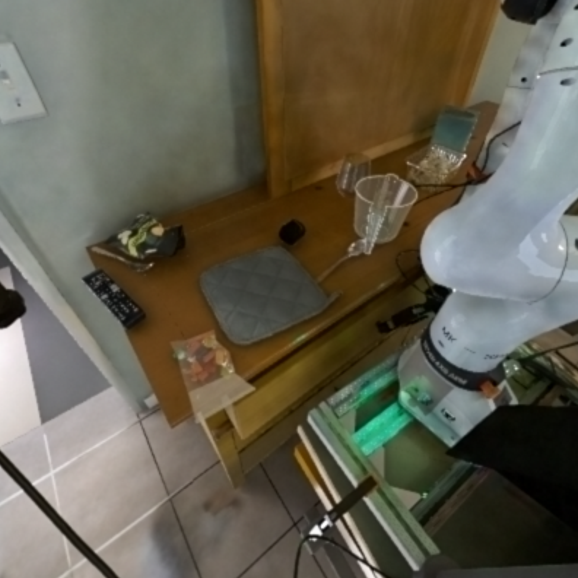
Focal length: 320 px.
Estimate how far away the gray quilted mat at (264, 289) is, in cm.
67.2
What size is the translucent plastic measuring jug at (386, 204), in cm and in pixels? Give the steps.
Real size ≈ 16.1 cm
Endpoints: (386, 175), (386, 242)
Apparent size = 242 - 175 = 67 px
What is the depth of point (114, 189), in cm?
72.3
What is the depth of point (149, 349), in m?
0.567
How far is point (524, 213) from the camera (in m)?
0.332
